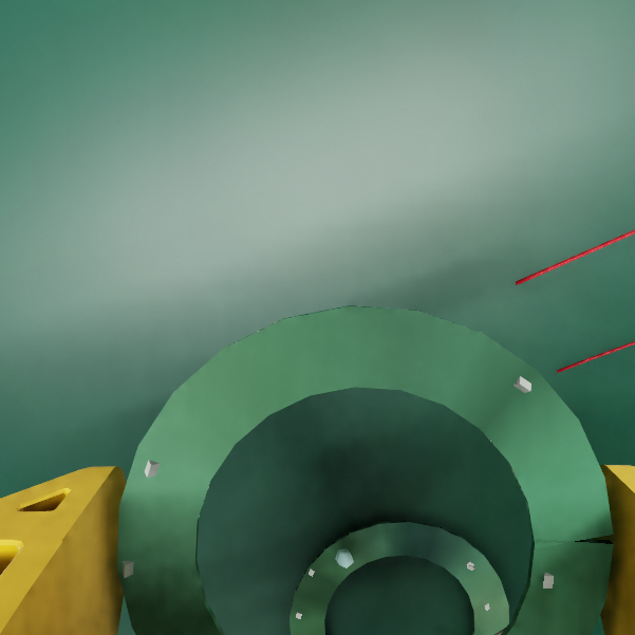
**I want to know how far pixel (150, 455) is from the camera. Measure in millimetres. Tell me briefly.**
From the viewpoint of this photo, pixel (150, 455) is 81 mm away.

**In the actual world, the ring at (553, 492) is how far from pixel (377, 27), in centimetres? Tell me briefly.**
The 3D distance between the ring at (553, 492) and pixel (377, 27) comes to 13 cm.

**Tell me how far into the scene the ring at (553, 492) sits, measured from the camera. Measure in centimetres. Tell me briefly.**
The camera is separated from the ring at (553, 492) by 8 cm.

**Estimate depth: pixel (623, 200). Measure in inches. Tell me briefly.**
The distance from the camera to pixel (623, 200) is 7 in.

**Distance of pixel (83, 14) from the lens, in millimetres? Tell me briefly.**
The estimated depth of pixel (83, 14) from the camera is 163 mm.

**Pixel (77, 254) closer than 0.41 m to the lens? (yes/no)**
Yes.

